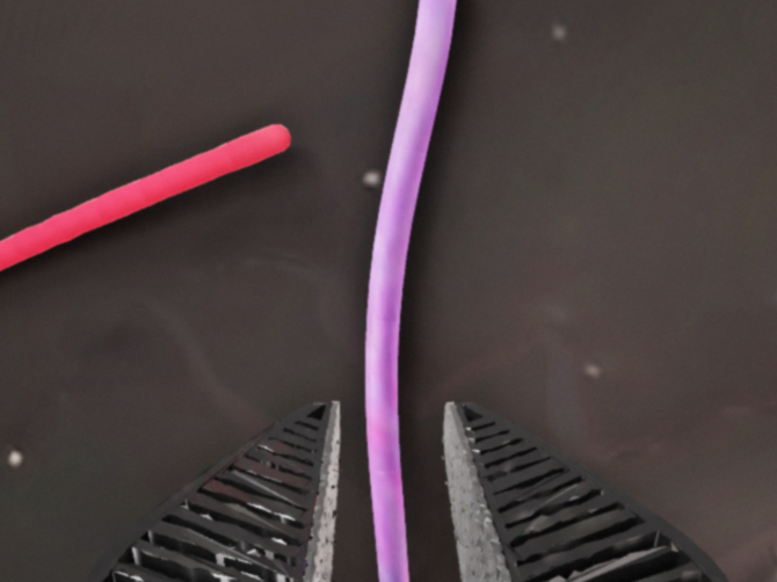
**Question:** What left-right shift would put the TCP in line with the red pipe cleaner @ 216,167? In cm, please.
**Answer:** left 3.1

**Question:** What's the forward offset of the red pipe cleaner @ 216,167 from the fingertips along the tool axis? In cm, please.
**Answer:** 2.4

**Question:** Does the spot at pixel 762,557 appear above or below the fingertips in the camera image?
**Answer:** Below

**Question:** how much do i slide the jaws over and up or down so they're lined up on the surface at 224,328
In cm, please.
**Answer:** left 3.3, up 0.1

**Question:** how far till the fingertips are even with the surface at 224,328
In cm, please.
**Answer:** 2.6

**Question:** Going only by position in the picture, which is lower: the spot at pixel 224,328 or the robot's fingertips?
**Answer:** The robot's fingertips

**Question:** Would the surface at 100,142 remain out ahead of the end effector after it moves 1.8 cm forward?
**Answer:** Yes

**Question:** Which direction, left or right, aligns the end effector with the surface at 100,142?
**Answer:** left

